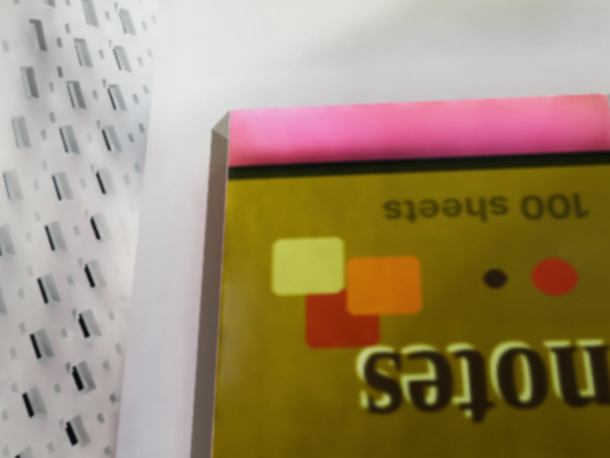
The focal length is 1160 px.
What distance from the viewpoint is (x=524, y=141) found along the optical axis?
242 millimetres

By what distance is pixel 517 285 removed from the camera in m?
0.223

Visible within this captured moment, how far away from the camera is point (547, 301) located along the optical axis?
0.724ft

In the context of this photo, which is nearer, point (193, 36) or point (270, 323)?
point (270, 323)

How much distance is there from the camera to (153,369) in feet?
0.772

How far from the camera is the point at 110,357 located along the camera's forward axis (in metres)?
0.231

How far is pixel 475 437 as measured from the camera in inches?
8.13

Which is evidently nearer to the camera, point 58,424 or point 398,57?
point 58,424

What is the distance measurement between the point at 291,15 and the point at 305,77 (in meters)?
0.021

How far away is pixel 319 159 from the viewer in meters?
0.244

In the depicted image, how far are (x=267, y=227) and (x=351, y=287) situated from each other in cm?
2.3

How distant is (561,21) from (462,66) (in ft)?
0.092

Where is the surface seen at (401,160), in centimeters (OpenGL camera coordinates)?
(2.0, 1.4, -24.2)

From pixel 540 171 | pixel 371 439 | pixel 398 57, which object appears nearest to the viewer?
pixel 371 439

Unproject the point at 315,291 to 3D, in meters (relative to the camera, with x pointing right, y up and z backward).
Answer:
(0.002, -0.012, -0.226)

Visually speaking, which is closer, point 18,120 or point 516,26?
point 18,120

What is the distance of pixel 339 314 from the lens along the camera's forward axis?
0.731 feet

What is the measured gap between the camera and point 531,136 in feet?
0.797

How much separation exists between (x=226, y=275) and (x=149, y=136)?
2.10 inches

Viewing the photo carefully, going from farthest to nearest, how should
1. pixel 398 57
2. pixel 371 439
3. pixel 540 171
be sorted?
pixel 398 57 → pixel 540 171 → pixel 371 439

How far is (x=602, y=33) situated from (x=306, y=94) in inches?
2.86

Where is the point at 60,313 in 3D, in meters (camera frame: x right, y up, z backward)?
(-0.046, -0.016, -0.216)

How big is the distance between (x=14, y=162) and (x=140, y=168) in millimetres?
55
